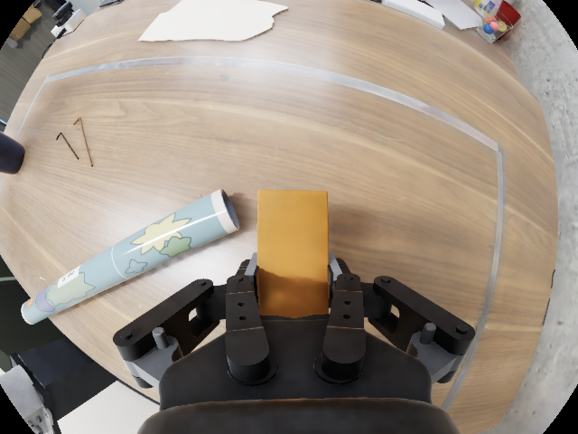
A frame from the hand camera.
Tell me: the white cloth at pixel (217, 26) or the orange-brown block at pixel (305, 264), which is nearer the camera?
The orange-brown block.
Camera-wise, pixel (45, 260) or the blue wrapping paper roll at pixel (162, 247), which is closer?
The blue wrapping paper roll at pixel (162, 247).
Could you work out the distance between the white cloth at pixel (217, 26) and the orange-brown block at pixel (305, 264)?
15.0 in.
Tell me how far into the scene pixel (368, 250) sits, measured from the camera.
8.9 in.
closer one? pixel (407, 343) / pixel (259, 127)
Pixel (407, 343).
